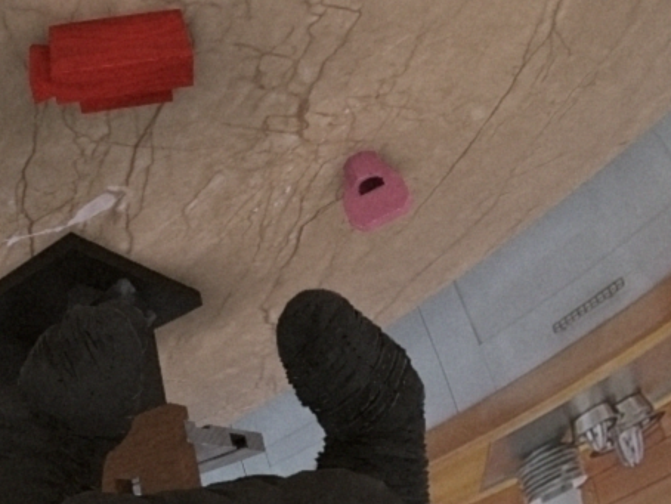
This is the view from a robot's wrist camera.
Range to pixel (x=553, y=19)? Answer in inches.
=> Looks like 13.4 inches.
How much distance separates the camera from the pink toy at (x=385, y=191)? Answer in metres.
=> The camera is 0.381 metres from the pink toy at (x=385, y=191).
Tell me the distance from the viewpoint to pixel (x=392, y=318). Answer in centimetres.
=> That's 65.4 centimetres.
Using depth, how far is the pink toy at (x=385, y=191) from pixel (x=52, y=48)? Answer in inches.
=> About 8.4 inches.
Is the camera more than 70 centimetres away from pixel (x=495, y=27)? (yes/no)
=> no
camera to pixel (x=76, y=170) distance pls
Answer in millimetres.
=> The camera is 323 millimetres from pixel (x=76, y=170).
